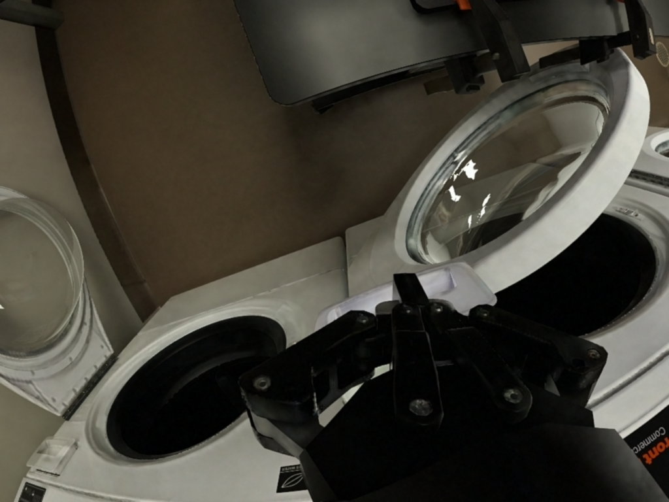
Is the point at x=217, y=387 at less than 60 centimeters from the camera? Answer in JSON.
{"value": false}
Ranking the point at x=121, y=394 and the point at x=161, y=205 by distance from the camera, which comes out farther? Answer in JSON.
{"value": "point at x=161, y=205"}
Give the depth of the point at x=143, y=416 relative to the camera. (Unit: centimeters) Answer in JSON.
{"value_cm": 63.7}
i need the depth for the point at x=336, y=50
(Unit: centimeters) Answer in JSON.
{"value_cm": 23.5}
